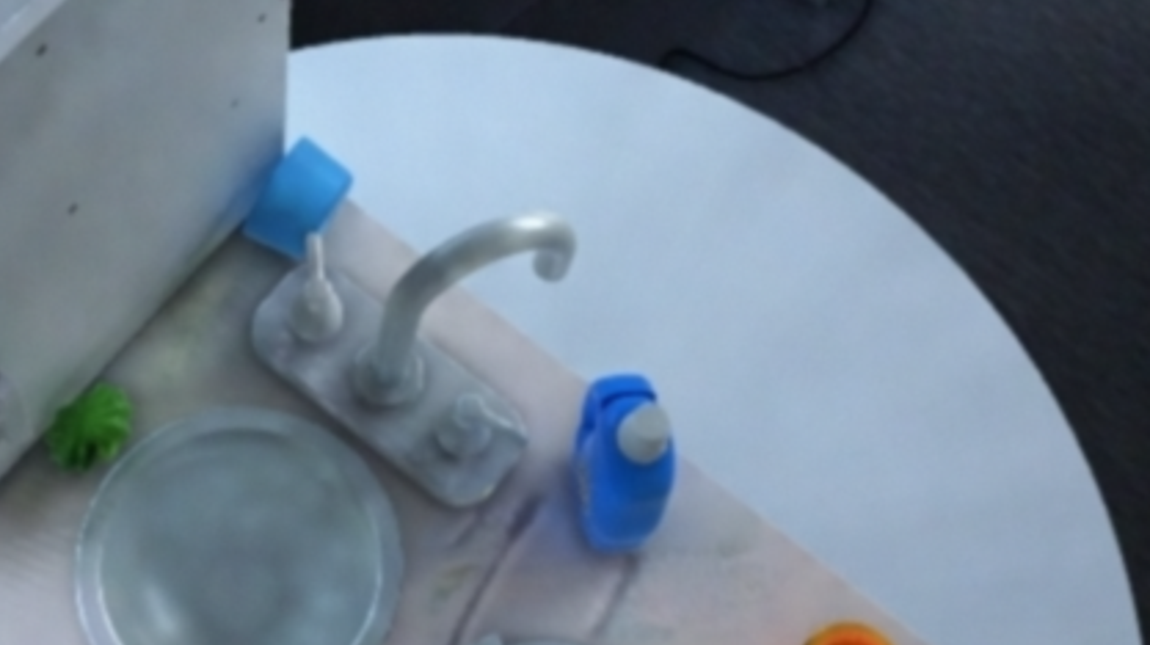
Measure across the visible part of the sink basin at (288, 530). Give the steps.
Actual span ≈ 16.6 cm
Opposite edges: (74, 570), (402, 570)
Apparent span = 402 − 74 = 328 px
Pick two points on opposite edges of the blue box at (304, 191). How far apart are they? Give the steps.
Actual span ≈ 5.8 cm
Opposite edges: (270, 244), (330, 154)
Apparent span = √((330 − 270)² + (244 − 154)²) = 108 px
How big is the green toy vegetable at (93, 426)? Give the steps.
Actual span ≈ 4.7 cm
Opposite edges: (51, 457), (128, 402)
Apparent span = √((128 − 51)² + (457 − 402)²) = 95 px
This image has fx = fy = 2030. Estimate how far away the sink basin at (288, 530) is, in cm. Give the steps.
Distance = focal length × actual span ÷ apparent span = 2030 × 16.6 ÷ 328 = 102.7 cm
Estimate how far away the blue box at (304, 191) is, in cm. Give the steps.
Distance = focal length × actual span ÷ apparent span = 2030 × 5.8 ÷ 108 = 109.0 cm
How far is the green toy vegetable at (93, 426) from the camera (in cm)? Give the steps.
Distance = focal length × actual span ÷ apparent span = 2030 × 4.7 ÷ 95 = 100.4 cm
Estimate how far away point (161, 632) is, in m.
1.066
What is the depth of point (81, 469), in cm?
103.5
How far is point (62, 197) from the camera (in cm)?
87.1
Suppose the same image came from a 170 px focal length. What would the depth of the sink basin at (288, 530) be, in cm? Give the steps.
Distance = focal length × actual span ÷ apparent span = 170 × 16.6 ÷ 328 = 8.6 cm
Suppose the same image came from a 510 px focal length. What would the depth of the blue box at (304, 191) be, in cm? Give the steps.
Distance = focal length × actual span ÷ apparent span = 510 × 5.8 ÷ 108 = 27.4 cm
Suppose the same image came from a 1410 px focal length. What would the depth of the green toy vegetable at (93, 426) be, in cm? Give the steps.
Distance = focal length × actual span ÷ apparent span = 1410 × 4.7 ÷ 95 = 69.8 cm
